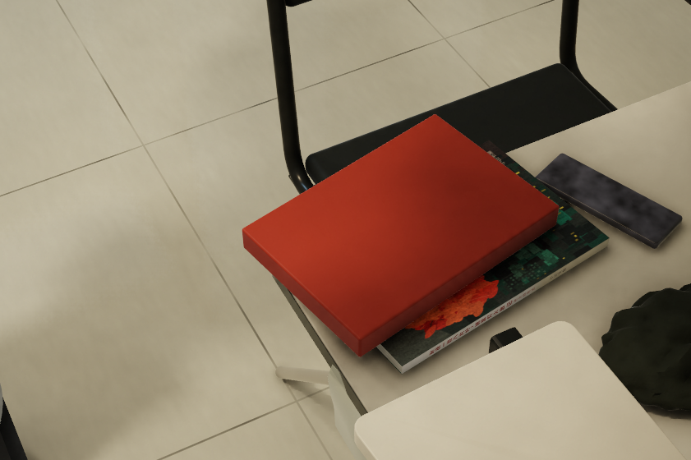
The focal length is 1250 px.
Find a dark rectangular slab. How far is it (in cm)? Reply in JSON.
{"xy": [642, 223], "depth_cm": 101.4}
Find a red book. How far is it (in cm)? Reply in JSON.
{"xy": [365, 268], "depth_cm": 96.0}
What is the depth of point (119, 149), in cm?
216.8
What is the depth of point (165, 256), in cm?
199.2
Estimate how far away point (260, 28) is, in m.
2.38
